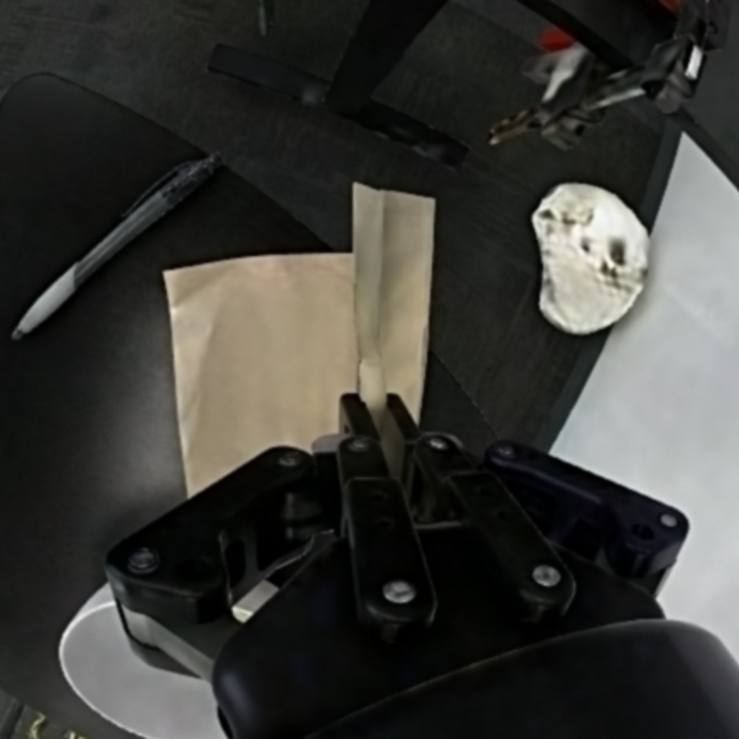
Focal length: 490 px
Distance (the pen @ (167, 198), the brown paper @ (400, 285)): 11.8 cm
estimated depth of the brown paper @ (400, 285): 23.4 cm
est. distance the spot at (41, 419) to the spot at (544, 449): 138.4 cm
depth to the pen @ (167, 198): 20.2 cm
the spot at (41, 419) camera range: 23.1 cm
